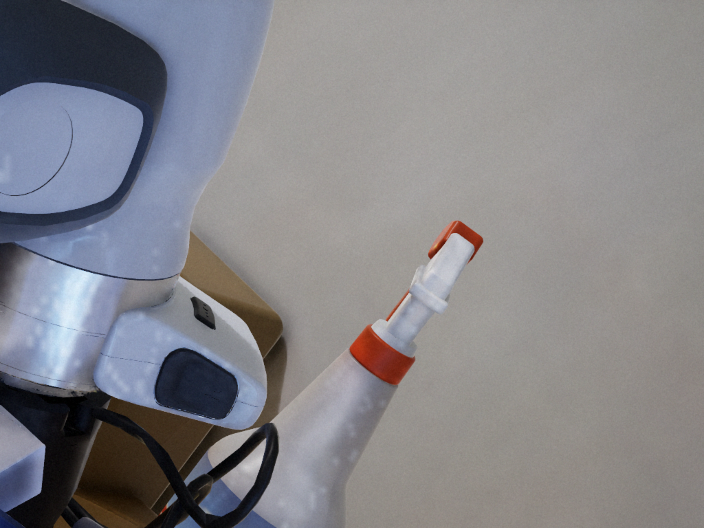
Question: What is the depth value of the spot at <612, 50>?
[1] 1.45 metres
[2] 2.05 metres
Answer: [1]

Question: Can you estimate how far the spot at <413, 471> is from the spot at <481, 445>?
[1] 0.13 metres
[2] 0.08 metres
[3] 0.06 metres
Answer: [3]

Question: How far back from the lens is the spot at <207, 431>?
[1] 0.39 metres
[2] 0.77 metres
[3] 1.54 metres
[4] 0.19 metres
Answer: [3]

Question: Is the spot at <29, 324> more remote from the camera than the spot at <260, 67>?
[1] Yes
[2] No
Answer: [2]

